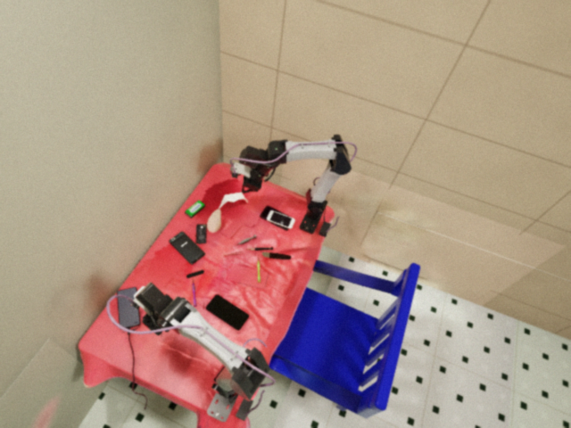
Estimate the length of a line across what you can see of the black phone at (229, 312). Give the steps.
Real span ≈ 15.9 cm
Edge pixels: (210, 300), (244, 323)
Span in pixels = √((244 − 210)² + (323 − 300)²) = 41 px
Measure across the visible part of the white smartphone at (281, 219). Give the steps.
Real span ≈ 11.9 cm
Edge pixels: (268, 215), (293, 224)
Span in pixels = √((293 − 268)² + (224 − 215)²) = 27 px
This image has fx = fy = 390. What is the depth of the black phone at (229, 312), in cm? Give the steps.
Distance from the camera = focal length × real span ÷ span in pixels = 390 × 15.9 ÷ 41 = 151.2 cm
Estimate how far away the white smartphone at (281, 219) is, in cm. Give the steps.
Distance from the camera = focal length × real span ÷ span in pixels = 390 × 11.9 ÷ 27 = 171.9 cm
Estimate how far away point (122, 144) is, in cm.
118.1
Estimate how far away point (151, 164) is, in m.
1.384
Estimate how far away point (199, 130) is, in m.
1.644
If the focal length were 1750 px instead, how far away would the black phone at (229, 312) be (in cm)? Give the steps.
Distance from the camera = focal length × real span ÷ span in pixels = 1750 × 15.9 ÷ 41 = 678.7 cm
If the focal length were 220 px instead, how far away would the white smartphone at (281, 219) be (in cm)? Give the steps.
Distance from the camera = focal length × real span ÷ span in pixels = 220 × 11.9 ÷ 27 = 97.0 cm
